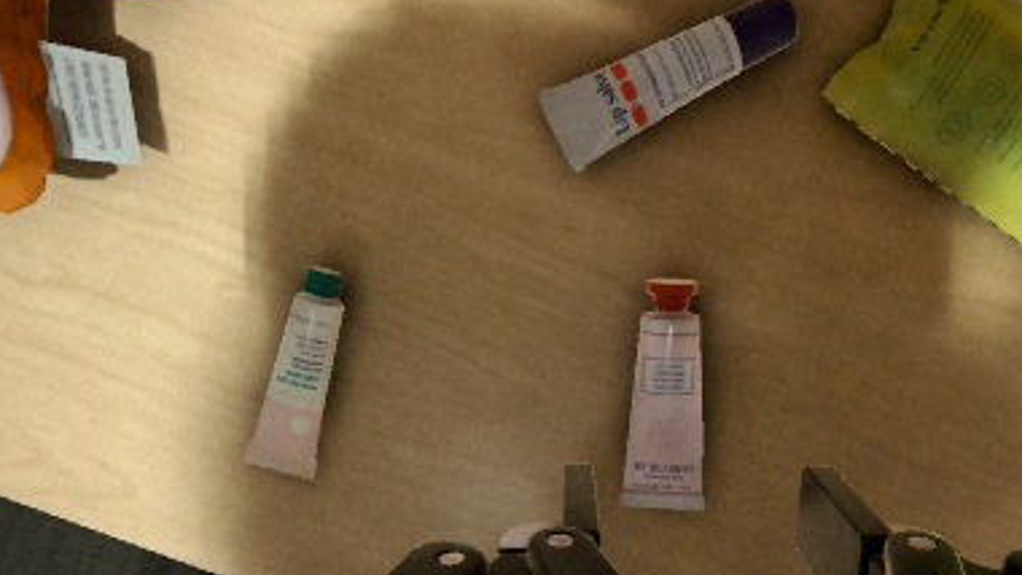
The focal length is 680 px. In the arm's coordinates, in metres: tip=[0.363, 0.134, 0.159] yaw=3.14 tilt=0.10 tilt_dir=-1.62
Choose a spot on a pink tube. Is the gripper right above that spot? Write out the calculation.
Pink tube: at (662, 364)
Spot straight below the gripper: (661, 437)
Offset right in the image ≈ -0.001 m
Offset up in the image ≈ 0.026 m
Image right, in the arm's axes = (cos(yaw), sin(yaw)) = (cos(3.14), sin(3.14)) = (-1.000, 0.002)
Image up, in the arm's axes = (-sin(yaw), cos(yaw)) = (-0.002, -1.000)
Move = offset right × image right + offset up × image up = -0.001 × (-1.000, 0.002) + 0.026 × (-0.002, -1.000) = (0.001, -0.026) m
Goal = tip + move = (0.363, 0.134) + (0.001, -0.026) = (0.364, 0.108) m
Length of the move = √(0.001² + (-0.026)²) = 0.026 m
Lined up (within 0.02 m)? 0.026 ≥ 0.02, so no
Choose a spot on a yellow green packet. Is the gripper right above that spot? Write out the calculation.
Yellow green packet: at (1001, 138)
Spot straight below the gripper: (661, 437)
Offset right in the image ≈ 0.105 m
Offset up in the image ≈ 0.100 m
Image right, in the arm's axes = (cos(yaw), sin(yaw)) = (cos(3.14), sin(3.14)) = (-1.000, 0.002)
Image up, in the arm's axes = (-sin(yaw), cos(yaw)) = (-0.002, -1.000)
Move = offset right × image right + offset up × image up = 0.105 × (-1.000, 0.002) + 0.100 × (-0.002, -1.000) = (-0.105, -0.100) m
Goal = tip + move = (0.363, 0.134) + (-0.105, -0.100) = (0.258, 0.034) m
Length of the move = √((-0.105)² + (-0.100)²) = 0.145 m
Lined up (within 0.02 m)? 0.145 ≥ 0.02, so no
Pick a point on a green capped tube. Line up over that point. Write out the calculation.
Green capped tube: at (270, 444)
Spot straight below the gripper: (661, 437)
Offset right in the image ≈ -0.133 m
Offset up in the image ≈ -0.005 m
Image right, in the arm's axes = (cos(yaw), sin(yaw)) = (cos(3.14), sin(3.14)) = (-1.000, 0.002)
Image up, in the arm's axes = (-sin(yaw), cos(yaw)) = (-0.002, -1.000)
Move = offset right × image right + offset up × image up = -0.133 × (-1.000, 0.002) + (-0.005) × (-0.002, -1.000) = (0.133, 0.005) m
Goal = tip + move = (0.363, 0.134) + (0.133, 0.005) = (0.496, 0.139) m
Length of the move = √(0.133² + 0.005²) = 0.133 m
Lined up to begin with (within 0.02 m)? 0.133 ≥ 0.02, so no
